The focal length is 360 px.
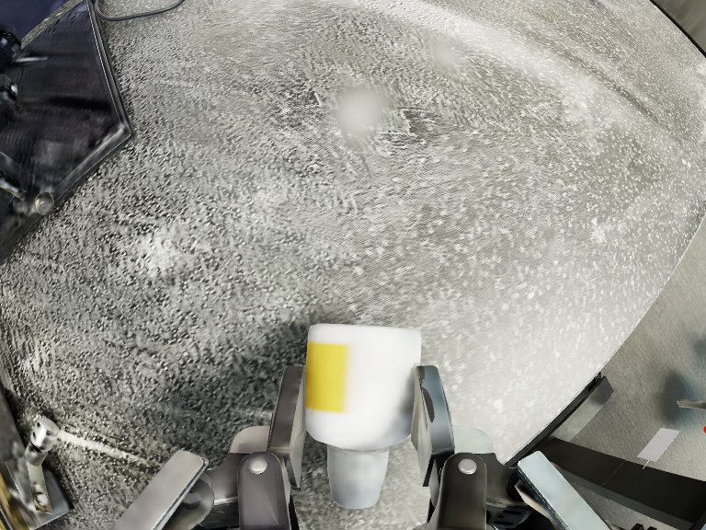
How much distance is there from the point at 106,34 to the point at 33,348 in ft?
0.933

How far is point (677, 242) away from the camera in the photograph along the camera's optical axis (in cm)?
18.2

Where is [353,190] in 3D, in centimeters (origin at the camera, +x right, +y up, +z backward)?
(0.0, 4.0, -18.9)

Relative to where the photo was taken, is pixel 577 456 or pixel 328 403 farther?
pixel 577 456

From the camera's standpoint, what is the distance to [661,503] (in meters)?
0.351

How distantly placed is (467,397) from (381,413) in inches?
2.78

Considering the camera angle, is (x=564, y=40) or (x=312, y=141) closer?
(x=312, y=141)

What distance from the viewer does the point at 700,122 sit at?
213mm

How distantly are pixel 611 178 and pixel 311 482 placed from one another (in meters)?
0.258

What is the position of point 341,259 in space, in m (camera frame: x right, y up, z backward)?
(-0.006, 0.003, -0.180)

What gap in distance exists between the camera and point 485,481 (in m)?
0.075

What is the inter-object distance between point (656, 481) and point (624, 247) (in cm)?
61.0

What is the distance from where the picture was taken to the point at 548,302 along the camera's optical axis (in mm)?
174

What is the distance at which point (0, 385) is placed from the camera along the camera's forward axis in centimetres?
14.4

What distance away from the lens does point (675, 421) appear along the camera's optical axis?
0.917m

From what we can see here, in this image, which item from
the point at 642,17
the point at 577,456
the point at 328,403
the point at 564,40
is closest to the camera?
the point at 328,403

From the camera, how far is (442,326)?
0.171m
